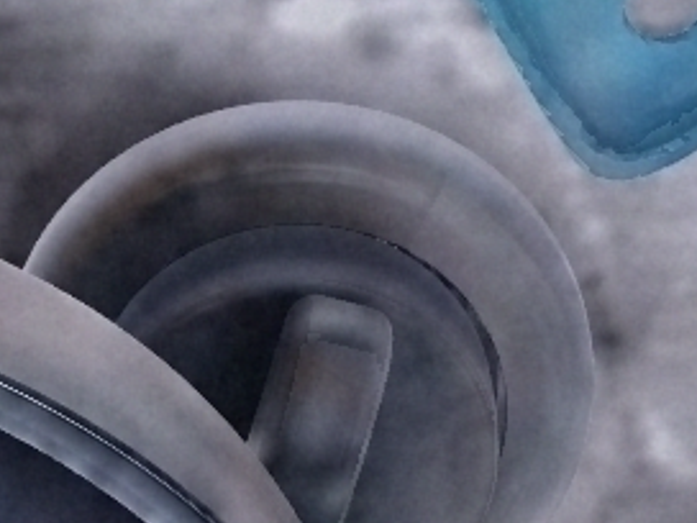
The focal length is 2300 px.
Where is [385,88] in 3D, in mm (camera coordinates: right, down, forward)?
(3, -15, 200)

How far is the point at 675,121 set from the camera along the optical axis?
198 millimetres

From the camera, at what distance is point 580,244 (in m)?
0.206

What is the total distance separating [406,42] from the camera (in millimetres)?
198

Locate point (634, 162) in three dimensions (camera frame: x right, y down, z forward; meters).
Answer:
(0.024, -0.008, 0.195)

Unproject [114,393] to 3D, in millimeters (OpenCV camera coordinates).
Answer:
(-15, 8, 143)

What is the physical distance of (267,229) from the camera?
201 mm

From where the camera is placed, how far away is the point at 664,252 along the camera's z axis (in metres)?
0.207

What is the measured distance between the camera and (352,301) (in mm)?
193

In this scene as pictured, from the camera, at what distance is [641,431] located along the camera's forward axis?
0.214 metres

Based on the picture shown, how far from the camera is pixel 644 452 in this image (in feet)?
0.704

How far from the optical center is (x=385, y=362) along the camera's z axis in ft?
0.624
